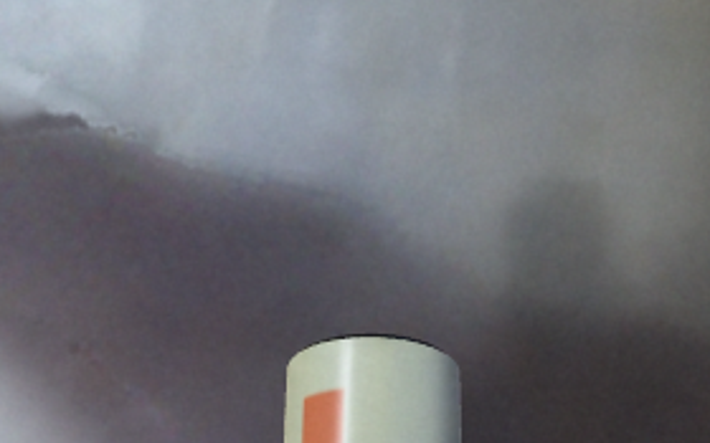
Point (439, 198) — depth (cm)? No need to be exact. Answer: ~23 centimeters.
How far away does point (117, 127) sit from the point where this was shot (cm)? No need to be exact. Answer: ~23 centimeters.
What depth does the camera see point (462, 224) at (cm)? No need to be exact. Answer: ~22 centimeters.
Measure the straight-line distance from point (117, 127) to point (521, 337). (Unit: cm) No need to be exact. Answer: ~7 centimeters.
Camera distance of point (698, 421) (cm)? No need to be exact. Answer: ~21 centimeters.
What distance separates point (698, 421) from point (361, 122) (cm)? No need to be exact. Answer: ~7 centimeters.
